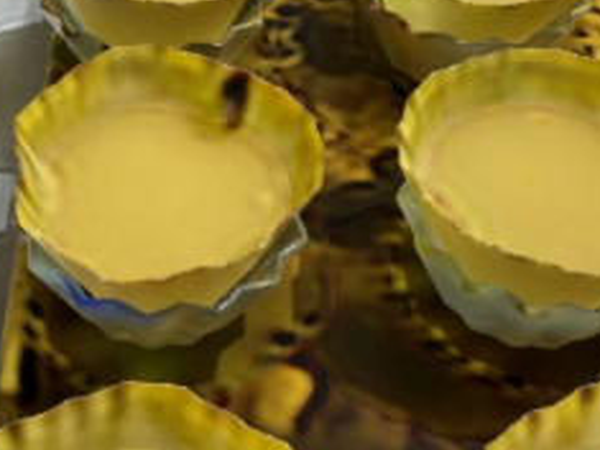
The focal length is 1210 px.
**I need to know: is point column 238, row 37 over 30 centimetres from the camera?**
no

**Based on this photo, what's the distance between point column 238, row 37 and point column 394, row 369? [cm] Round it. Just the number.**
6

**How far apart are point column 473, row 279 and point column 499, row 65 in real space, point to point? [cm] Round it. Just the number.**
3

**If you measured straight from point column 24, row 402 to point column 218, row 134 with a ruler, what would you get? [cm] Round it. Just the number.**
4

**depth of point column 499, row 65
[cm] Round it. Just the number.**
17

**what is distance of point column 259, row 129 to the camera
[cm] Round it. Just the number.**
16

